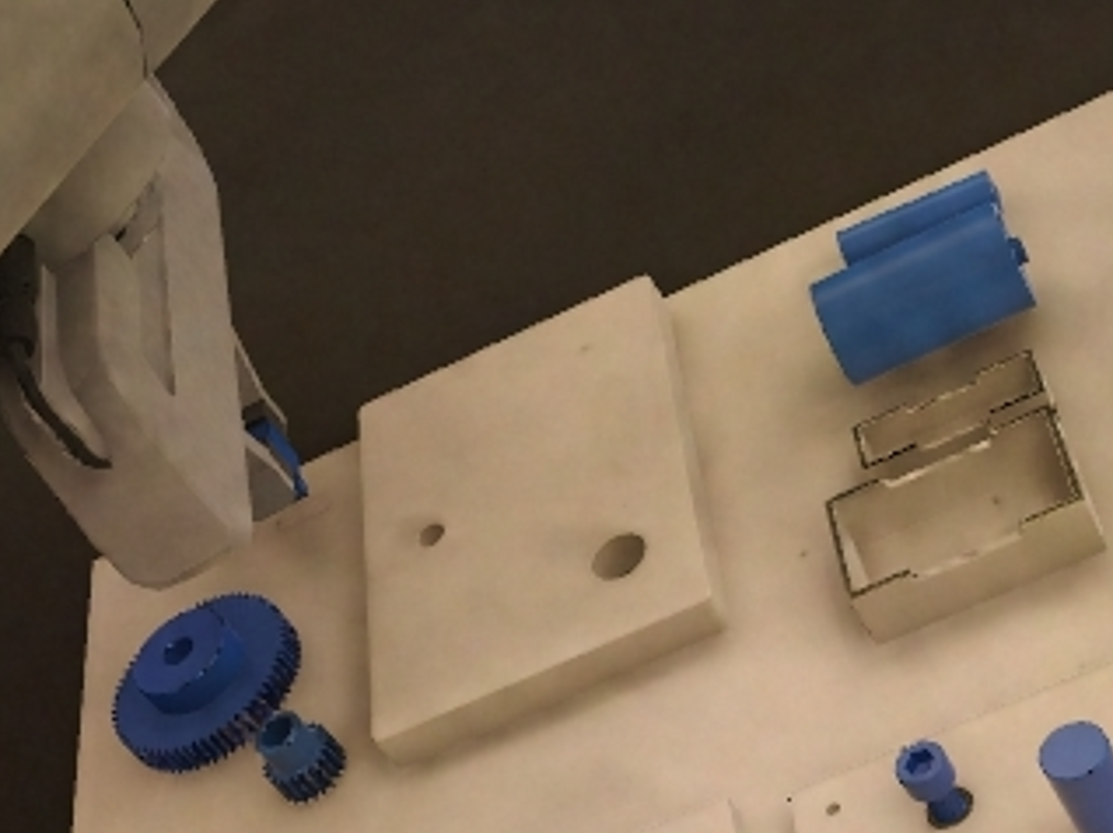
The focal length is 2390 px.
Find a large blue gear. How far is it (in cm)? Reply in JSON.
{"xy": [159, 715], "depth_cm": 72.8}
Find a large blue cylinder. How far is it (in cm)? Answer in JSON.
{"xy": [978, 253], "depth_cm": 66.9}
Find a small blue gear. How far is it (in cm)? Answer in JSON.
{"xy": [292, 743], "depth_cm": 67.8}
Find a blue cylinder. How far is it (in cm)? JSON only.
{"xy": [1093, 761], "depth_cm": 51.5}
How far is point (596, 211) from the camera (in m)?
0.830
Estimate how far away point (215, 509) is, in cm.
64.5
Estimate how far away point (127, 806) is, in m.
0.724
